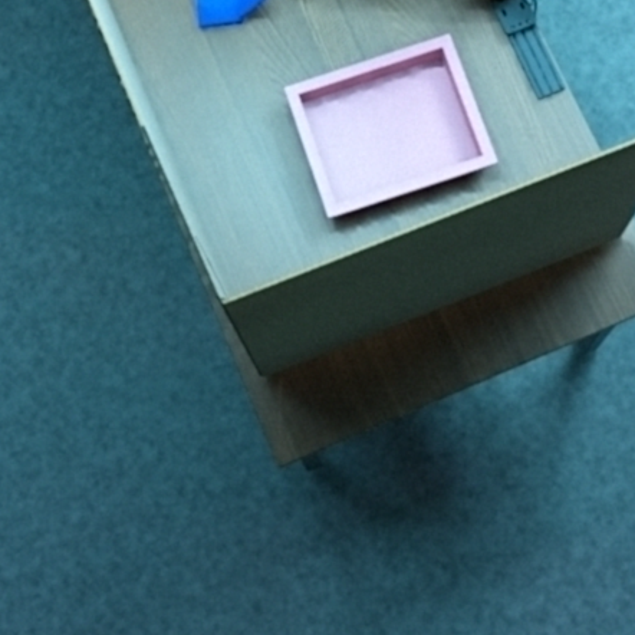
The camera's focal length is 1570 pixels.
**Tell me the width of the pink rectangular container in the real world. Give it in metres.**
My estimate is 0.35 metres.

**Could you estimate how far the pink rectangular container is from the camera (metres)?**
It's 3.20 metres away.

